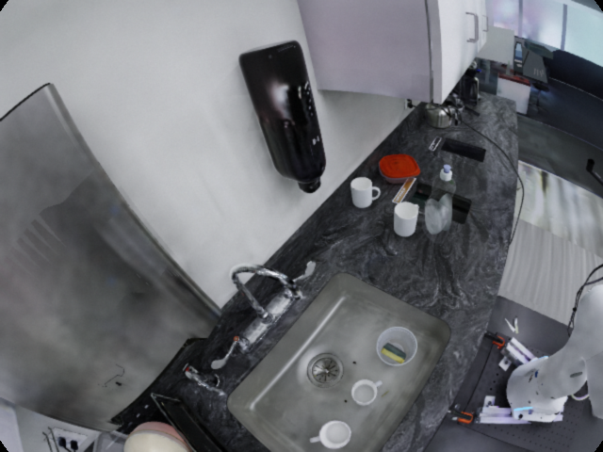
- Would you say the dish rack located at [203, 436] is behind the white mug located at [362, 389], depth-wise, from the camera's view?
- No.
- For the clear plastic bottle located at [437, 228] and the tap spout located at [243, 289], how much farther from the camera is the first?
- Roughly 0.132 m.
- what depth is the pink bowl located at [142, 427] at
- Roughly 0.328 m.
